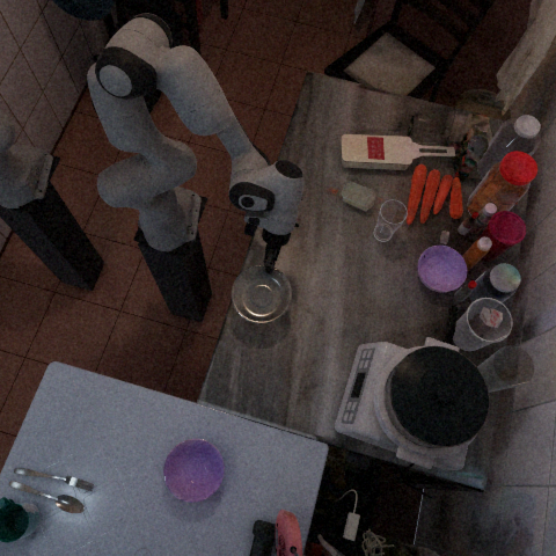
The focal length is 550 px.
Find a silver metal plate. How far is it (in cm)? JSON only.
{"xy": [254, 295], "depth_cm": 155.8}
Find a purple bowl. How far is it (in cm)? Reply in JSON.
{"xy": [190, 463], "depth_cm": 145.8}
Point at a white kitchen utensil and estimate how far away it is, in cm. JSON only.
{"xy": [395, 151], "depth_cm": 177.3}
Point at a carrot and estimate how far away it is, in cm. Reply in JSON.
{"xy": [428, 203], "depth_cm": 174.2}
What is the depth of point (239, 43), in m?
2.926
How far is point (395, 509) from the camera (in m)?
2.155
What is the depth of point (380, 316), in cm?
163.4
